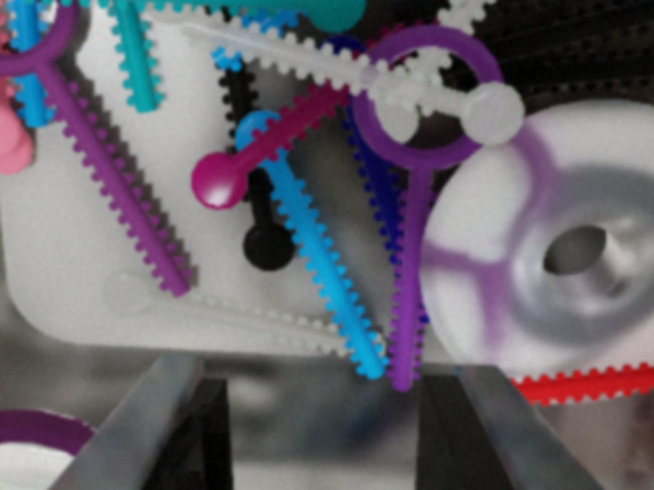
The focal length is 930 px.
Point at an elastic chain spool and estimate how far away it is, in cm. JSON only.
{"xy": [561, 140], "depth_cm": 16.8}
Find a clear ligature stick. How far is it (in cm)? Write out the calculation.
Location: (494, 117)
Endpoints: (187, 12), (522, 123)
Span in pixels = √((522 - 187)² + (123 - 12)²) = 353 px
Actual span ≈ 6.1 cm
Distance from the camera = focal length × actual span / span in pixels = 930 × 6.1 / 353 = 16.1 cm
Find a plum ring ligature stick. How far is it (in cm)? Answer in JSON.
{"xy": [113, 176], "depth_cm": 17.9}
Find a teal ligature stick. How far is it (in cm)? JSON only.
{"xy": [336, 11], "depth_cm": 16.1}
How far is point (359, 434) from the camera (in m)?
0.20
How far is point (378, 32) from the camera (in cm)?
17.3
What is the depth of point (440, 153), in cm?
17.1
